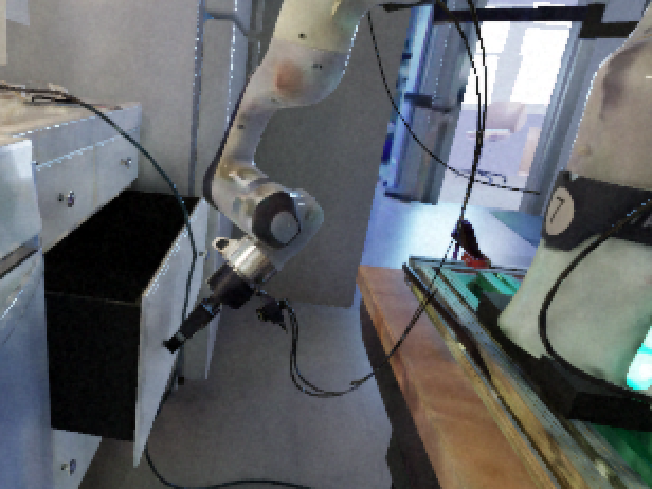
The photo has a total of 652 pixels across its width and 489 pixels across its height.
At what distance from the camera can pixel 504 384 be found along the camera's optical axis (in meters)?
0.46

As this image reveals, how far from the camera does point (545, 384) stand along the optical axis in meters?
0.45

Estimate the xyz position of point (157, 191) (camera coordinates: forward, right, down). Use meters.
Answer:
(1.378, -0.500, -0.152)

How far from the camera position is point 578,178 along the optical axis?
442 mm

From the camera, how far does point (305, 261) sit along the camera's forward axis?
8.051 ft

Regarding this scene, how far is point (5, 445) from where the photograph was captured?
1.832ft

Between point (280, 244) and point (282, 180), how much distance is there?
152.3 cm

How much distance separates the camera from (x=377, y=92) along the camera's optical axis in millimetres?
2258

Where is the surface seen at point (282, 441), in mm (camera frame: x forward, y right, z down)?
(1537, -165, 577)

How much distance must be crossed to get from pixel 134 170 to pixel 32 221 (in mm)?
761

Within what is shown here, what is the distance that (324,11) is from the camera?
2.207 feet

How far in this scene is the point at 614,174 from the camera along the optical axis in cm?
42.6

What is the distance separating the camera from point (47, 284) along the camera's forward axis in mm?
1214

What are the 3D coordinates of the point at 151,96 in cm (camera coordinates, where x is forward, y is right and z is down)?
(129.3, -48.8, -40.0)
